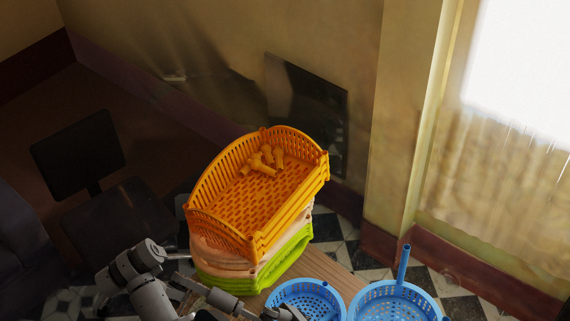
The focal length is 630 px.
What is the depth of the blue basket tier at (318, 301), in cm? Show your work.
True size ≈ 26.4 cm
Edge pixels: (273, 290), (345, 308)
Size in pixels = √((345 - 273)² + (308 - 290)²) = 74 px
Distance = focal length × true size / size in pixels = 630 × 26.4 / 74 = 224.8 cm
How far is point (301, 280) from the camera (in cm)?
229.5
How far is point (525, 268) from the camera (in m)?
2.748
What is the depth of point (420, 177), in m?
2.772
